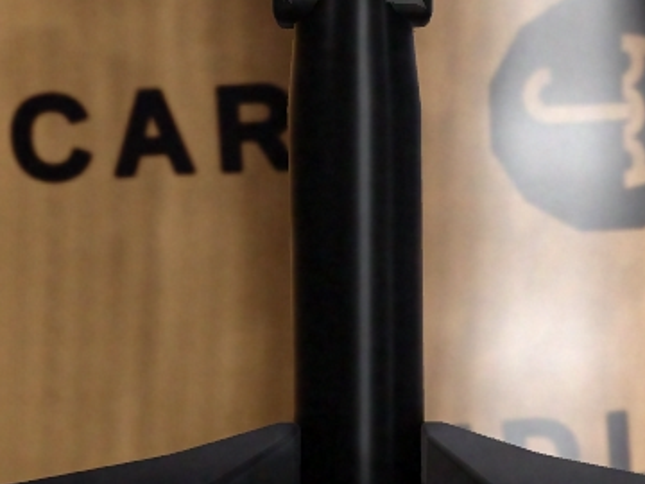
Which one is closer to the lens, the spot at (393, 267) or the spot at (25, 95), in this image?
The spot at (393, 267)
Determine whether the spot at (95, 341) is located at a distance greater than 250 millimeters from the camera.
No
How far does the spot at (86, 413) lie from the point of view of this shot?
Around 172 millimeters
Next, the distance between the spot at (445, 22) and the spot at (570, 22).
Around 17 millimeters
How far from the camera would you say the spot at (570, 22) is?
Around 162 millimeters
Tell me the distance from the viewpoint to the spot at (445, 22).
Around 163 millimeters
